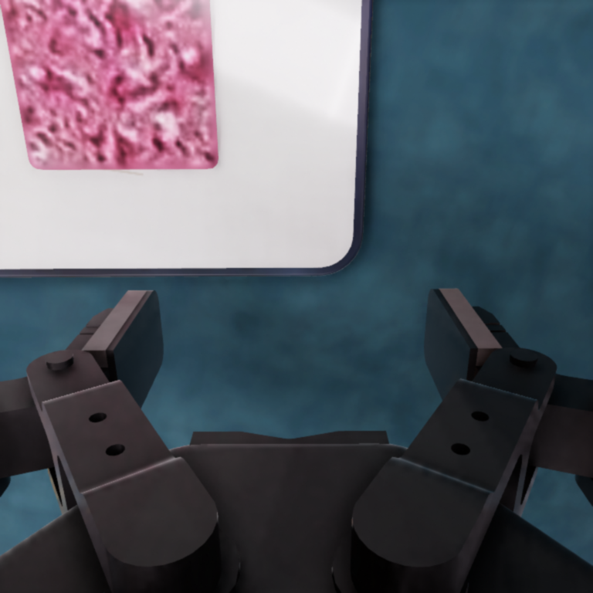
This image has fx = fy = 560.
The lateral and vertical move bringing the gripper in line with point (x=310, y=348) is one centimetre to the right and three centimetres down.
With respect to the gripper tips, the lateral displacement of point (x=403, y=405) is four centimetres to the right.
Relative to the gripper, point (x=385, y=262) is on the right.
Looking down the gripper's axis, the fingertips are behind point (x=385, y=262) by four centimetres.
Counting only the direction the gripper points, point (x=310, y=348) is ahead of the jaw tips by four centimetres.
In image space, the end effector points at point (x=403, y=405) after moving down.
